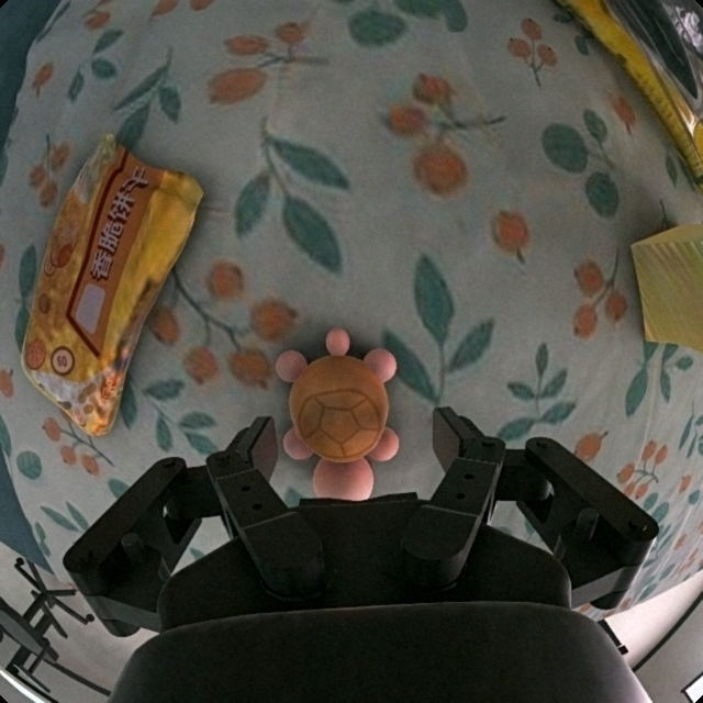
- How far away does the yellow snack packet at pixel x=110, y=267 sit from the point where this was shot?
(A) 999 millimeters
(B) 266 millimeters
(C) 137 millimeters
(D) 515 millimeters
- (C)
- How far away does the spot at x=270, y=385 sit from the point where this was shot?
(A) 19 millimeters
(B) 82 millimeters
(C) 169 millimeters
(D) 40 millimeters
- (C)
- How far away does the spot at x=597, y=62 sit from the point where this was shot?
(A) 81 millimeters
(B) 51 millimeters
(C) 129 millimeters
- (C)
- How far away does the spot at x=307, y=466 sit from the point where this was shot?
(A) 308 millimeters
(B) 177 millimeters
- (B)
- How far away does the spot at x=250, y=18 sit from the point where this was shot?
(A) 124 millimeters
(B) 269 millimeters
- (A)
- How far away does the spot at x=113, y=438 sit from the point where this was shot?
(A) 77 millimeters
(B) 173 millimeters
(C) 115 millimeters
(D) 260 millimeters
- (B)
